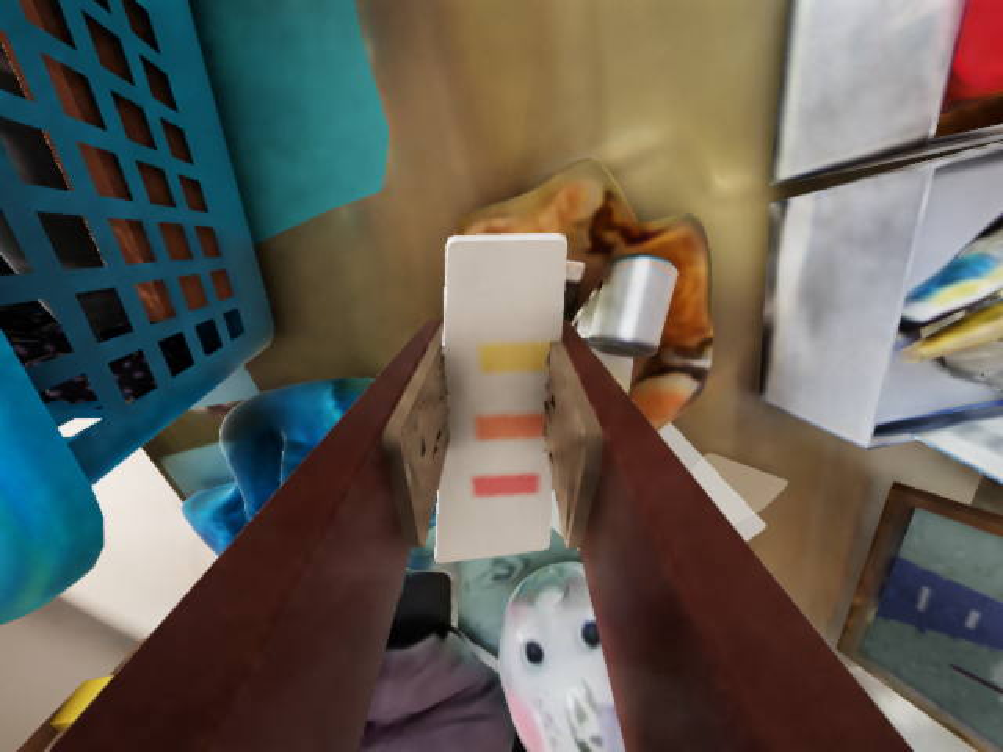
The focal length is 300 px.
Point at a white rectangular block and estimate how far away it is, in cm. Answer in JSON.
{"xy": [485, 325], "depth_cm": 5.6}
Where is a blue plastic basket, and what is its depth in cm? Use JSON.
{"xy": [39, 564], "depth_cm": 6.0}
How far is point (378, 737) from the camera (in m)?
0.218
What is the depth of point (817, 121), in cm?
13.3
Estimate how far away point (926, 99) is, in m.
0.102
